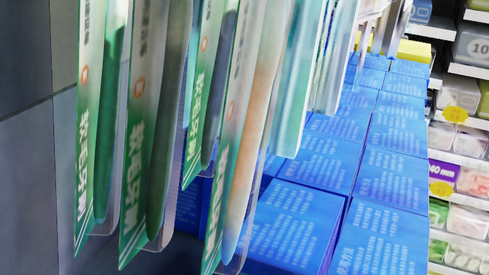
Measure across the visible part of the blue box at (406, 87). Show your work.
True size ≈ 7.0 cm
Edges: (383, 81), (426, 93)
Size in the image = √((426 − 383)² + (93 − 81)²) = 45 px
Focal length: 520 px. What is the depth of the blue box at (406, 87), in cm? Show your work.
Depth = focal length × true size / size in the image = 520 × 7.0 / 45 = 80.9 cm
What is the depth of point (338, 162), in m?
0.539
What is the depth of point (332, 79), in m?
0.465
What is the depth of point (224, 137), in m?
0.212
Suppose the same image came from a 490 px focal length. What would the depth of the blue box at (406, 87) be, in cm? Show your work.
Depth = focal length × true size / size in the image = 490 × 7.0 / 45 = 76.2 cm
